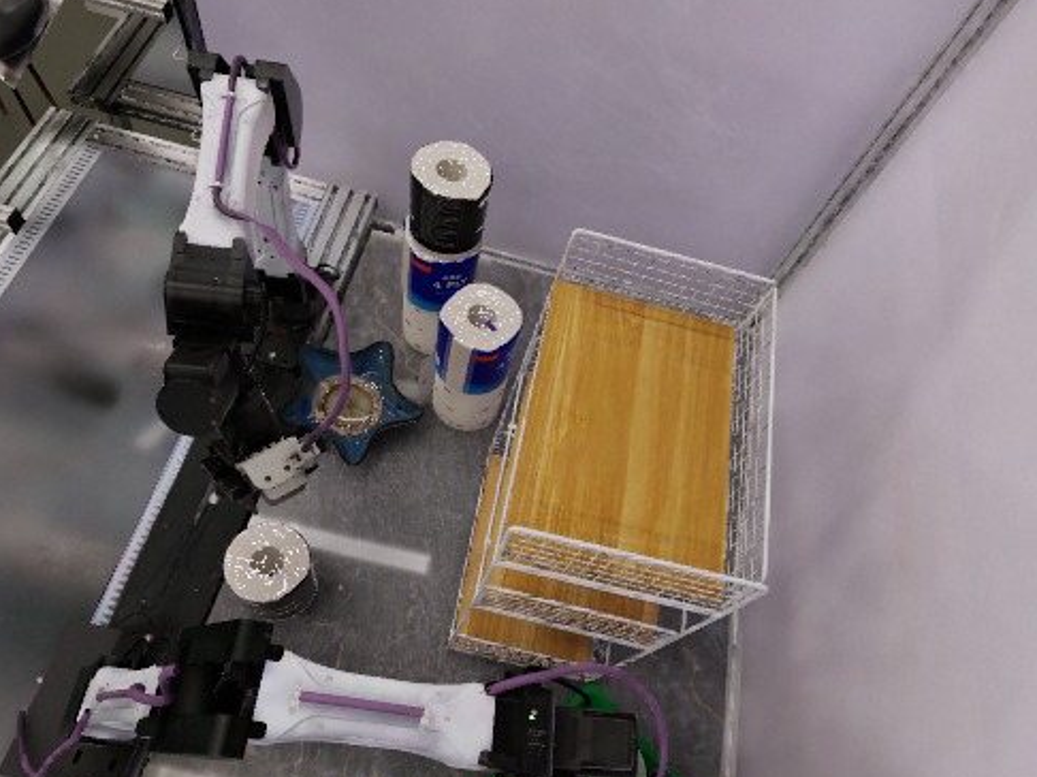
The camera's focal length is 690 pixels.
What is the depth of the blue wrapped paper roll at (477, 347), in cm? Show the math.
Actual size ≈ 14.9 cm
Edges: (472, 394), (484, 284)
Size in the image = √((484 - 472)² + (394 - 284)²) = 111 px
Depth = focal length × actual size / size in the image = 690 × 14.9 / 111 = 92.6 cm
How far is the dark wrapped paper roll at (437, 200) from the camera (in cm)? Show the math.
Actual size ≈ 10.0 cm
Edges: (409, 200), (488, 200)
Size in the image = 488 - 409 = 79 px
Depth = focal length × actual size / size in the image = 690 × 10.0 / 79 = 87.3 cm
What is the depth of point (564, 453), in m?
0.601
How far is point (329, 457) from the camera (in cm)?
101.8
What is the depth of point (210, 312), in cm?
62.6
